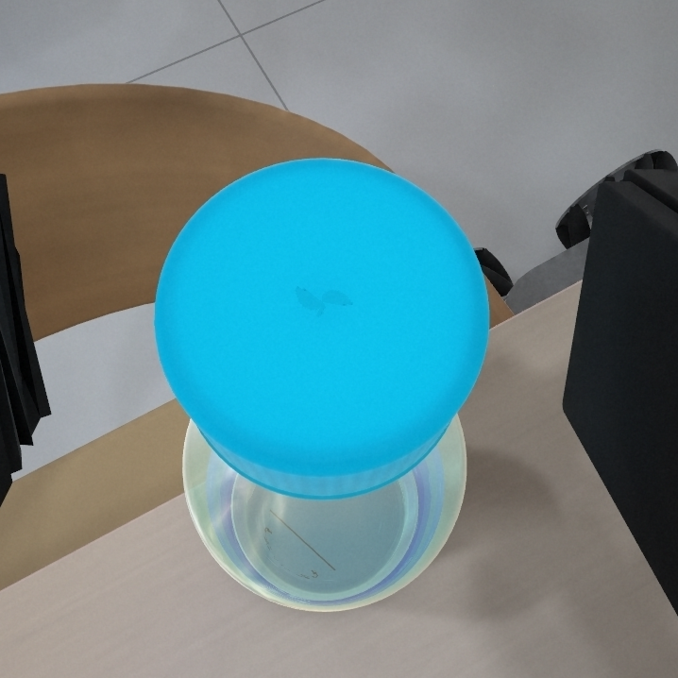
Operator: What distance is pixel column 27, row 239 from the camera at?
Robot: 0.407 m
Operator: I'd like the distance from the camera to pixel column 294, row 445.
Robot: 0.061 m
Operator: If you measured from the camera, how much farther would pixel column 132, row 468 be than pixel column 297, row 435?
Robot: 0.532 m
Operator: Pixel column 106, row 124 is further than pixel column 263, row 393 by how much?
Robot: 0.297 m
Operator: What distance separates pixel column 576, row 347 from the camera?
Robot: 0.083 m
